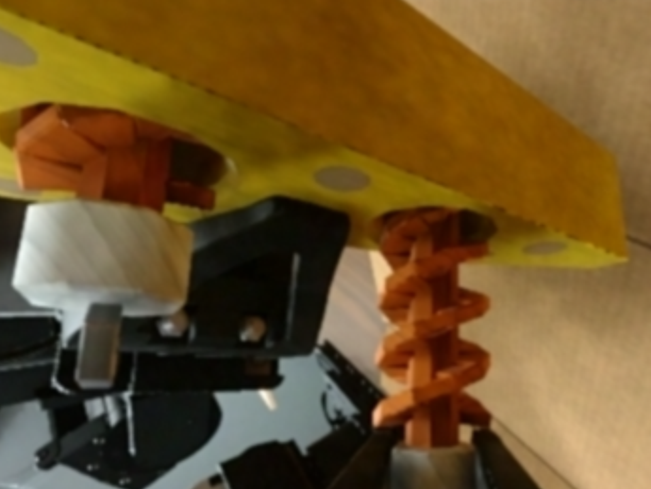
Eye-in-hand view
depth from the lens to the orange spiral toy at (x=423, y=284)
8.5cm
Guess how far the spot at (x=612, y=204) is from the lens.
10.5cm
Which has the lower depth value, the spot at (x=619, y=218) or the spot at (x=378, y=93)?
The spot at (x=378, y=93)
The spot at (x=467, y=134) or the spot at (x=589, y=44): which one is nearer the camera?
The spot at (x=467, y=134)
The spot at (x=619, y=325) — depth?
14.2cm
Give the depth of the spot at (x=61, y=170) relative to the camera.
6.9cm
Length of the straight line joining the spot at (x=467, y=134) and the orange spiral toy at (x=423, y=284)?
2.9cm
